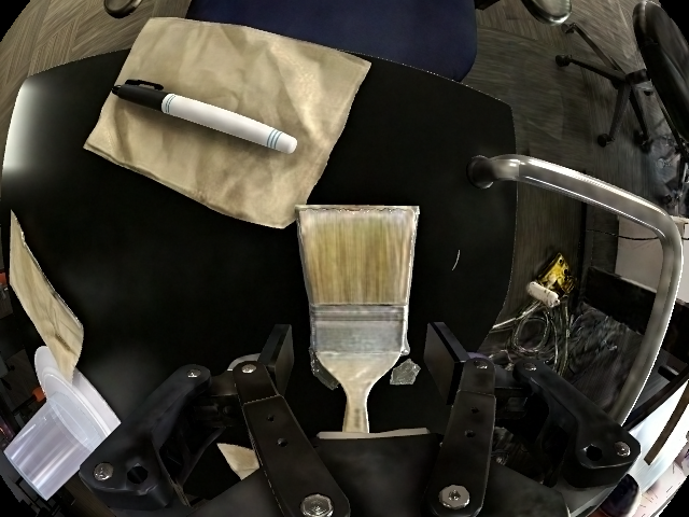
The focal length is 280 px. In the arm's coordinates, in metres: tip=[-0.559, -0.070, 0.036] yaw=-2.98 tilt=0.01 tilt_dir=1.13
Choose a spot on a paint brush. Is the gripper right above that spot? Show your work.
Paint brush: pixel (375, 246)
Spot straight below the gripper: (359, 330)
Offset right in the picture ~ 0.007 m
Offset up in the picture ~ 0.044 m
Picture right, in the arm's axes = (cos(yaw), sin(yaw)) = (cos(-2.98), sin(-2.98)) = (-0.987, -0.161)
Picture up, in the arm's axes = (-sin(yaw), cos(yaw)) = (0.161, -0.987)
Move = offset right * picture right + offset up * picture up = 0.007 * (-0.987, -0.161) + 0.044 * (0.161, -0.987) = (0.000, -0.045) m
Target = tip + move = (-0.559, -0.070) + (0.000, -0.045) = (-0.559, -0.115) m
Length of the move = sqrt(0.000**2 + (-0.045)**2) = 0.045 m
Lined up (within 0.02 m)? 0.045 >= 0.02, so no
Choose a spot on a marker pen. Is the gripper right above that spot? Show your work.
Marker pen: pixel (255, 130)
Spot straight below the gripper: (359, 330)
Offset right in the picture ~ -0.052 m
Offset up in the picture ~ 0.103 m
Picture right, in the arm's axes = (cos(yaw), sin(yaw)) = (cos(-2.98), sin(-2.98)) = (-0.987, -0.161)
Picture up, in the arm's axes = (-sin(yaw), cos(yaw)) = (0.161, -0.987)
Move = offset right * picture right + offset up * picture up = -0.052 * (-0.987, -0.161) + 0.103 * (0.161, -0.987) = (0.068, -0.093) m
Target = tip + move = (-0.559, -0.070) + (0.068, -0.093) = (-0.491, -0.163) m
Length of the move = sqrt(0.068**2 + (-0.093)**2) = 0.115 m
Lined up (within 0.02 m)? 0.115 >= 0.02, so no
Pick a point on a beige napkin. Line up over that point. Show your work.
Beige napkin: pixel (36, 284)
Spot straight below the gripper: (359, 330)
Offset right in the picture ~ -0.315 m
Offset up in the picture ~ 0.010 m
Picture right, in the arm's axes = (cos(yaw), sin(yaw)) = (cos(-2.98), sin(-2.98)) = (-0.987, -0.161)
Picture up, in the arm's axes = (-sin(yaw), cos(yaw)) = (0.161, -0.987)
Move = offset right * picture right + offset up * picture up = -0.315 * (-0.987, -0.161) + 0.010 * (0.161, -0.987) = (0.313, 0.041) m
Target = tip + move = (-0.559, -0.070) + (0.313, 0.041) = (-0.246, -0.029) m
Length of the move = sqrt(0.313**2 + 0.041**2) = 0.316 m
Lined up to begin with (within 0.02 m)? 0.316 >= 0.02, so no
